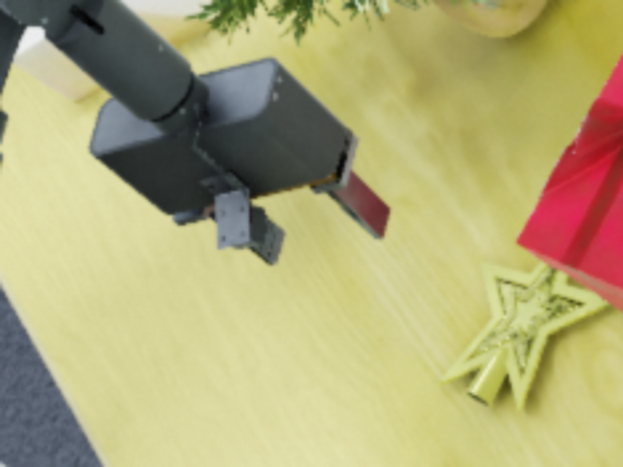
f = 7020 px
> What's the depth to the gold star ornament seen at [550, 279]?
15.2 ft from the camera.
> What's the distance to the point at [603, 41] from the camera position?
The camera is 15.5 ft from the point at [603, 41].
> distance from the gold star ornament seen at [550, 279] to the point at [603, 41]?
Around 0.6 ft, point to point.
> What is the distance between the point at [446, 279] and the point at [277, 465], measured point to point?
Straight line: 0.6 ft.
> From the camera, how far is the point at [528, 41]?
The camera is 15.7 ft from the point at [528, 41].
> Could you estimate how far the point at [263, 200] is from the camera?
16.2 ft from the camera.
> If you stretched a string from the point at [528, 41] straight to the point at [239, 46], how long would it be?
That's roughly 1.0 ft.
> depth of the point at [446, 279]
The point at [446, 279] sits about 15.5 ft away.
